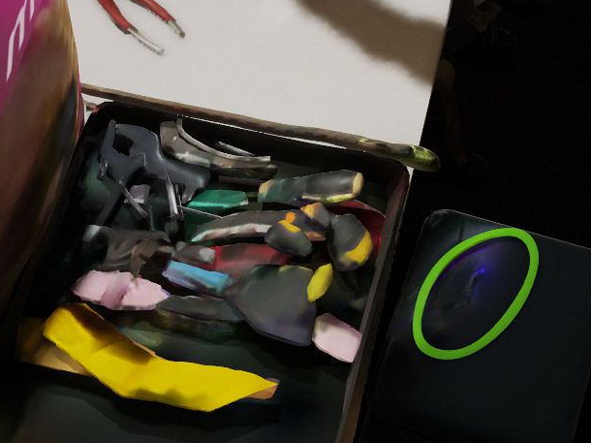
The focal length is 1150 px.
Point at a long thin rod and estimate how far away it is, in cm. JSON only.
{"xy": [374, 147], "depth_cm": 124.8}
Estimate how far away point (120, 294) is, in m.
1.247
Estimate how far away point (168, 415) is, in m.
1.222
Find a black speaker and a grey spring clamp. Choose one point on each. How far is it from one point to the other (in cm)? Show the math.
Black speaker: at (497, 358), depth ≈ 124.1 cm
Grey spring clamp: at (148, 153), depth ≈ 130.5 cm
Difference in the image plane ≈ 44.3 cm
Depth difference = 130.5 − 124.1 = 6.4 cm
Total distance = √(difference in the image plane² + depth difference²) = √(44.3² + 6.4²) = 44.8 cm
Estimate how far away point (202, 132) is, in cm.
132.5
